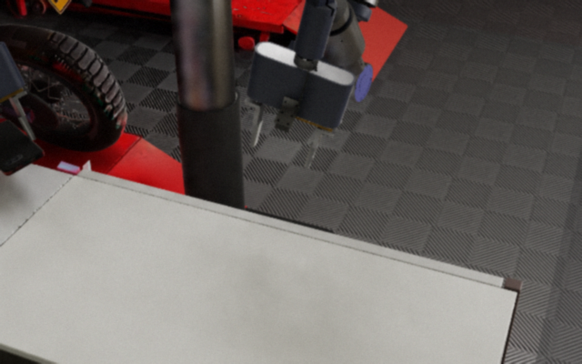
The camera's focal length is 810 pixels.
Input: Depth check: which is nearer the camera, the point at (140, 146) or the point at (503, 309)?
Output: point at (503, 309)
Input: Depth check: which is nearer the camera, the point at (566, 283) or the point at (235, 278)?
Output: point at (235, 278)
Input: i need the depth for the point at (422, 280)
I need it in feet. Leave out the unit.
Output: 4.3
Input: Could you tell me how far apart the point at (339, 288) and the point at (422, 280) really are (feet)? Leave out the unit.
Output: 0.4
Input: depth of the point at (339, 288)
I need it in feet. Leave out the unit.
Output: 4.2
